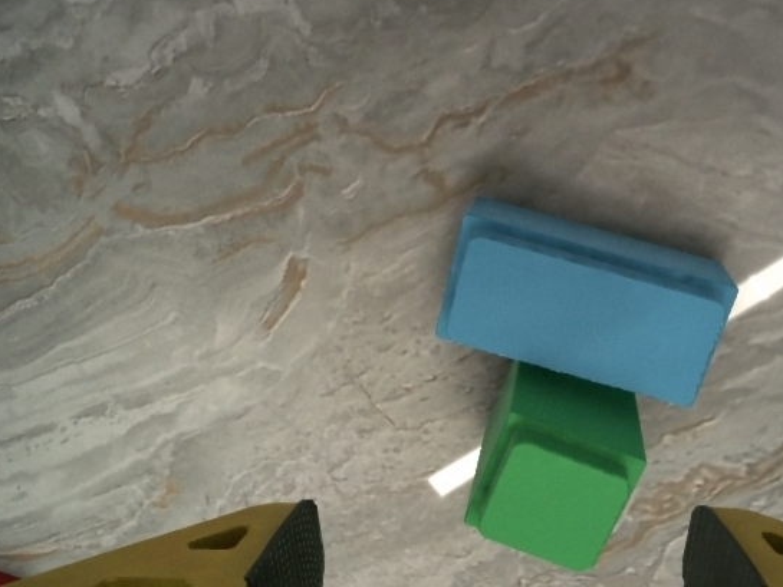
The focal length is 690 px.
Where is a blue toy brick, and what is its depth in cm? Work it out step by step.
Position in the image: (499, 260)
Endpoints: (451, 265), (719, 339)
Size in the image = √((719 − 451)² + (339 − 265)²) = 278 px
Real size ≈ 6.2 cm
Depth = focal length × real size / size in the image = 690 × 6.2 / 278 = 15.4 cm
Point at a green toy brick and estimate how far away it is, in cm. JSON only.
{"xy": [584, 434], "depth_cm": 14.9}
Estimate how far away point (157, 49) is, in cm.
17.0
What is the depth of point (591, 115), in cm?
16.4
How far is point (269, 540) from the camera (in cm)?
7.8
